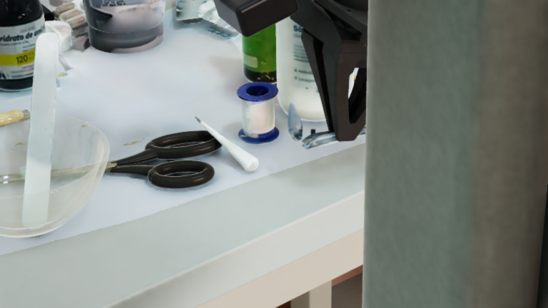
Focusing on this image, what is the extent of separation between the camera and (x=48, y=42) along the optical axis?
1.00 metres

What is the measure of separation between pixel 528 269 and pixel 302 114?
563mm

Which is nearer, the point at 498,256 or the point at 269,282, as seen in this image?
the point at 498,256

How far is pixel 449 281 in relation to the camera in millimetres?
507

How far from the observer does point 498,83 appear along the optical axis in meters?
0.46

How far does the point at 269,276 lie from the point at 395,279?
429 millimetres

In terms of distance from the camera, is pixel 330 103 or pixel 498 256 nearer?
pixel 498 256

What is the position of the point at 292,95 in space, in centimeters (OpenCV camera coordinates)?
(1.4, -4.4, 104.6)

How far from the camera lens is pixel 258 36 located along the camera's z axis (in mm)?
1089

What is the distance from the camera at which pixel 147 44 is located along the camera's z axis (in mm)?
1170

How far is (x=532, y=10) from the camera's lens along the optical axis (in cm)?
44.7

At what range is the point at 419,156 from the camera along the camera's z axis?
0.51 meters

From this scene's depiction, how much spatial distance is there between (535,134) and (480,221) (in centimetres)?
3.8

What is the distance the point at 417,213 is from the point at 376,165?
2.9 centimetres

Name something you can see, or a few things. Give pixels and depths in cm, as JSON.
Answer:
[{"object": "black handled scissors", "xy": [205, 176], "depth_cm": 96.6}, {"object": "white spatula", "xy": [42, 58], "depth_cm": 99.6}, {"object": "white tape roll", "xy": [252, 108], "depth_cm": 101.3}, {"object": "blue-grey clip", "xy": [309, 140], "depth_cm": 96.5}, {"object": "white plastic utensil", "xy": [248, 162], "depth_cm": 98.0}]

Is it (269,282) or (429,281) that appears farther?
(269,282)

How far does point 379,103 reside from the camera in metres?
0.52

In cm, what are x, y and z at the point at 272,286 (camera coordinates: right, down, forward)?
(-0.1, 9.3, 97.5)
